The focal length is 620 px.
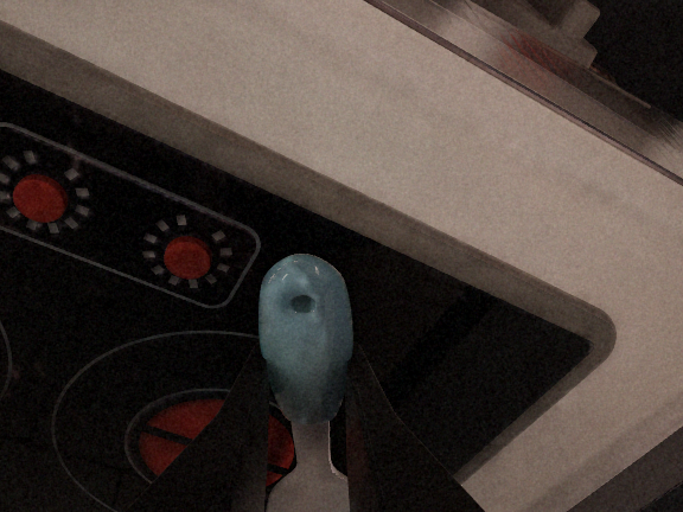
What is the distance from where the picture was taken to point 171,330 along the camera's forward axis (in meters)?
0.171

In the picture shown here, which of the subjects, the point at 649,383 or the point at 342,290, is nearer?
the point at 342,290

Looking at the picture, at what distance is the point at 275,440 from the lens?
0.662ft

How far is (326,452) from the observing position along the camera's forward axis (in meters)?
0.159

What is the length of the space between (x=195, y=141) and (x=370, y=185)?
4.3 centimetres

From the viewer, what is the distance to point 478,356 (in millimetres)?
183

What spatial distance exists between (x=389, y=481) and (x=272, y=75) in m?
0.086

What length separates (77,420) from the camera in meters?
0.192

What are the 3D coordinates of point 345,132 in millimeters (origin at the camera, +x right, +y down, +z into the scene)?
(1, -28, 143)

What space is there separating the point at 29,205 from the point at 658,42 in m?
0.422

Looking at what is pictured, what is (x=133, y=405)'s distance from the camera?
189 millimetres

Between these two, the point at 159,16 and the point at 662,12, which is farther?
the point at 662,12

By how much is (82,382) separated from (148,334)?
0.097ft

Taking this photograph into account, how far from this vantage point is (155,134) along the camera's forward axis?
13.6 centimetres

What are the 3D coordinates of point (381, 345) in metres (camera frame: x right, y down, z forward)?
(0.011, 0.025, 0.179)

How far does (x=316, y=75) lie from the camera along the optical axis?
0.443ft

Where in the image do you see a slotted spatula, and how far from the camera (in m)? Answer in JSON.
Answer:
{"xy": [302, 345], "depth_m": 0.126}

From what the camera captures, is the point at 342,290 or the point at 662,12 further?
the point at 662,12
